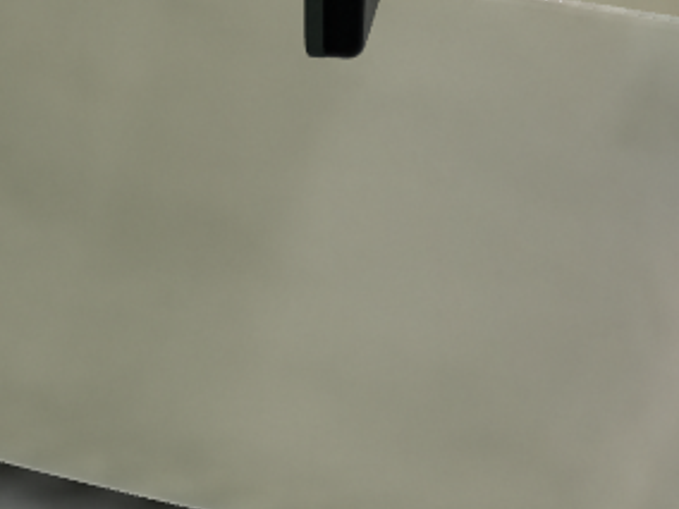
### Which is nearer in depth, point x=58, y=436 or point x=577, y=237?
Point x=577, y=237

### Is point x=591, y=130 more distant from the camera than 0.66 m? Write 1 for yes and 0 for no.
0

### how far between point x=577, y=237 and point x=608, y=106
0.026 m

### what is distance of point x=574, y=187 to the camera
0.371 m

